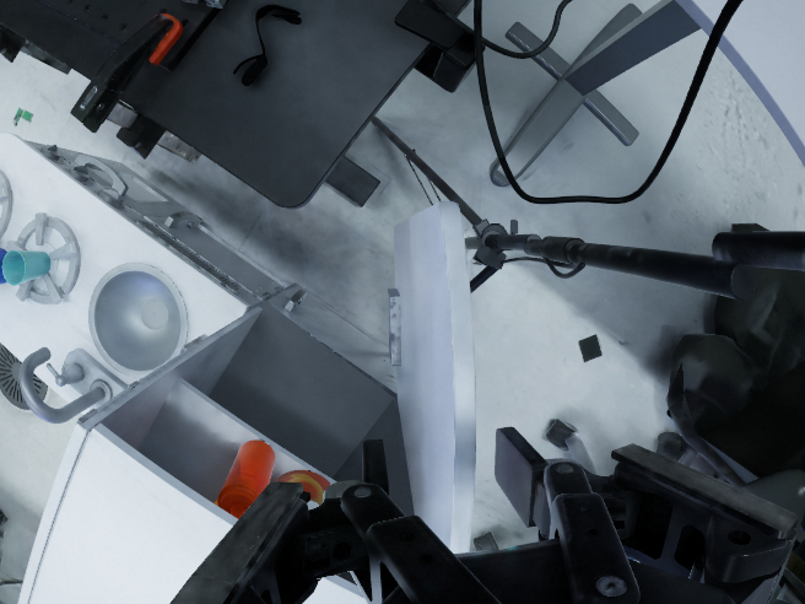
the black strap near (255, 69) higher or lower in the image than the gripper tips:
Higher
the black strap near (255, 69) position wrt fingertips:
Left: 10.3 cm, then up: 21.6 cm, then forward: 18.2 cm
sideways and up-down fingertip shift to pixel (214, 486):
Left: 16.7 cm, then down: 14.2 cm
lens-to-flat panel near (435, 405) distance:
24.3 cm
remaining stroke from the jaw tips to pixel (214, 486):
23.7 cm
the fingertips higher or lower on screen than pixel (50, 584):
Higher
